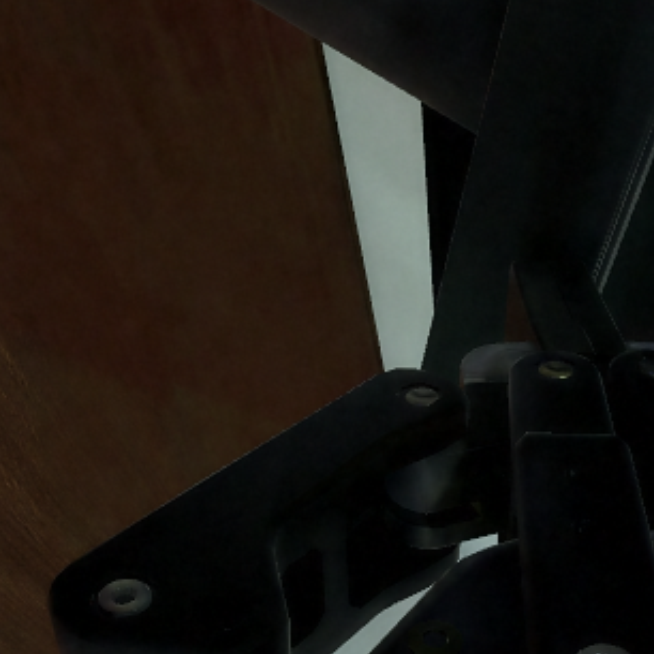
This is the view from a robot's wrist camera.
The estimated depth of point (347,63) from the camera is 5 ft.
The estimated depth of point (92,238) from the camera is 4 ft.
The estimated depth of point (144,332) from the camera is 5 ft.
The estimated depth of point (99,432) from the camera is 5 ft.
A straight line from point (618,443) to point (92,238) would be 4 ft long.
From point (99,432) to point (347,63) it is 2 ft.
